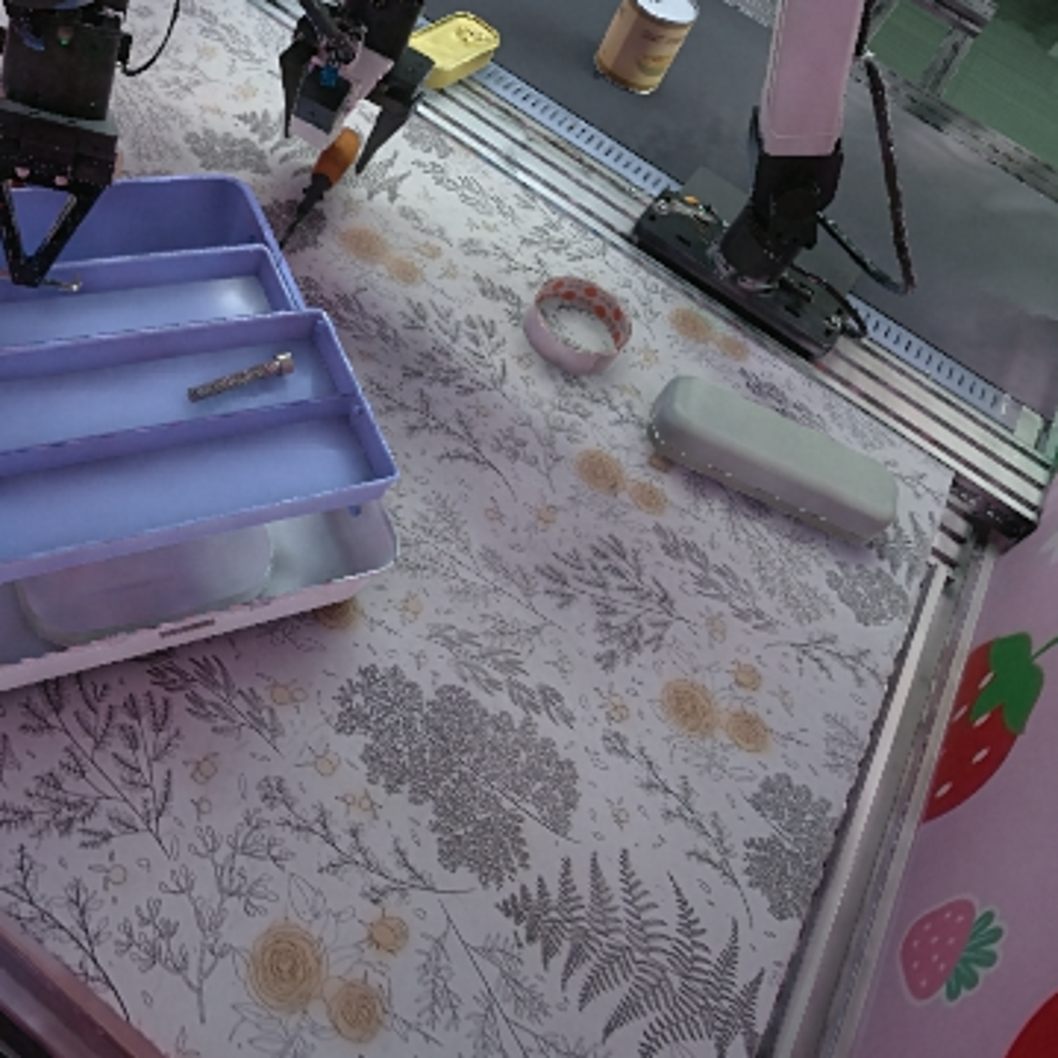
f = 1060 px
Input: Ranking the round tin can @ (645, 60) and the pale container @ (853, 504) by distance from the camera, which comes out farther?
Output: the round tin can
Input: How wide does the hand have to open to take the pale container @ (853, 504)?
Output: approx. 2.7 inches
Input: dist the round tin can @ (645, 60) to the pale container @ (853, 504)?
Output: approx. 20.4 inches
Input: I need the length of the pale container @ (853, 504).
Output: approx. 7.7 inches
